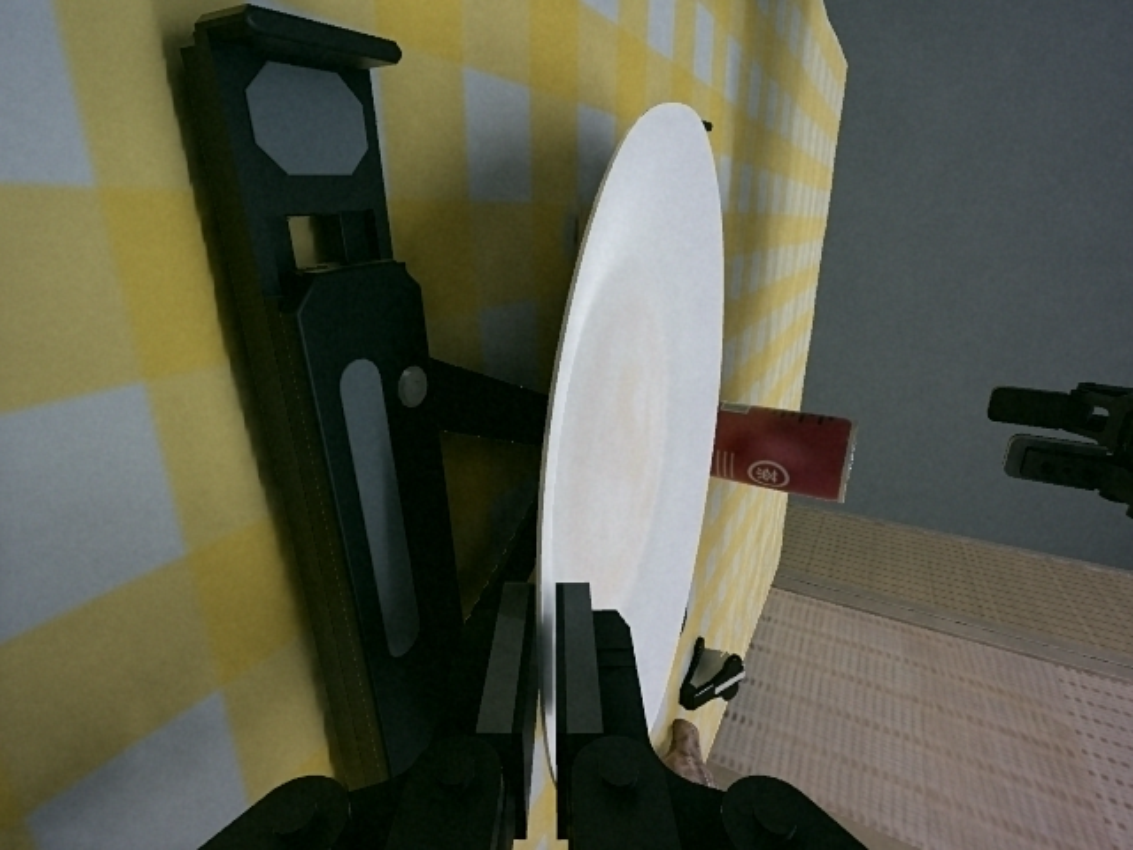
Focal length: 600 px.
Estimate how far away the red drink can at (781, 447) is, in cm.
36.0
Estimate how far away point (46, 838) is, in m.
0.085
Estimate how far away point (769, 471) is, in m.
0.354
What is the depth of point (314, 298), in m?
0.092
